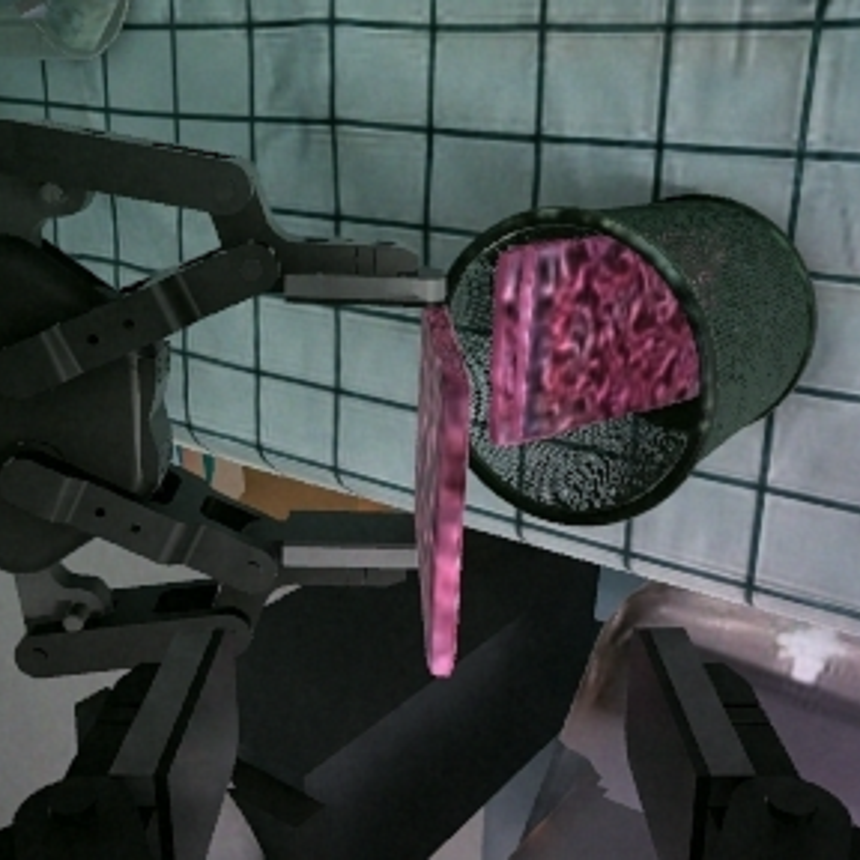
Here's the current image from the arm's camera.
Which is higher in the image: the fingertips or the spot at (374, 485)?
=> The spot at (374, 485)
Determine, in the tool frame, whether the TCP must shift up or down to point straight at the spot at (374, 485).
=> Down
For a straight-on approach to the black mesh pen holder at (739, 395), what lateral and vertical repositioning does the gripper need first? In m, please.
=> Right: 0.09 meters, up: 0.00 meters
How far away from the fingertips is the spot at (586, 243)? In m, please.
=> 0.19 meters
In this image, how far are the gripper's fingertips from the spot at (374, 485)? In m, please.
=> 0.33 meters
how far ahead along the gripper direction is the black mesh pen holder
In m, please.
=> 0.15 meters
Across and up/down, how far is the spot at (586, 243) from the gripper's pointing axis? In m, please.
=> Right: 0.05 meters, up: 0.04 meters
